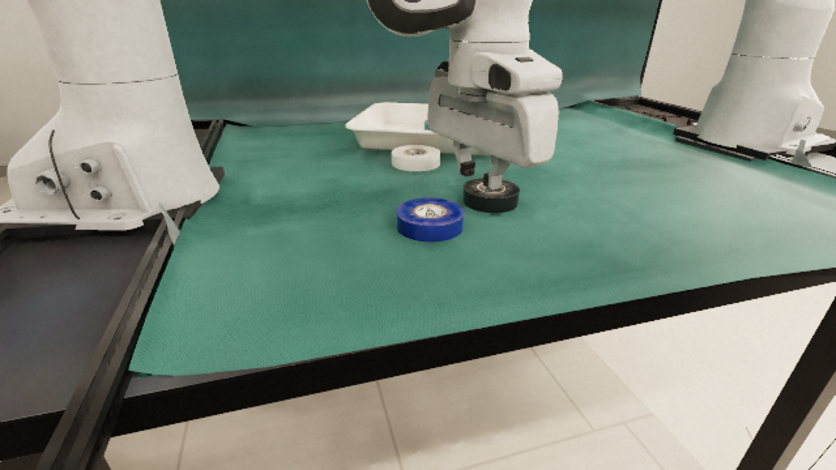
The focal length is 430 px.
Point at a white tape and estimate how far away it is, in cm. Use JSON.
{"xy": [425, 156], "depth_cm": 65.0}
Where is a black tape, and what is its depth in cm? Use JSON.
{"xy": [508, 197], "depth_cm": 51.0}
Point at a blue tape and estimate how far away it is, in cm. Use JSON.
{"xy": [410, 223], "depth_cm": 44.6}
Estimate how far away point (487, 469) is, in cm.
100.0
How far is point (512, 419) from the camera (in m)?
1.122
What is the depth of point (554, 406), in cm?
116.0
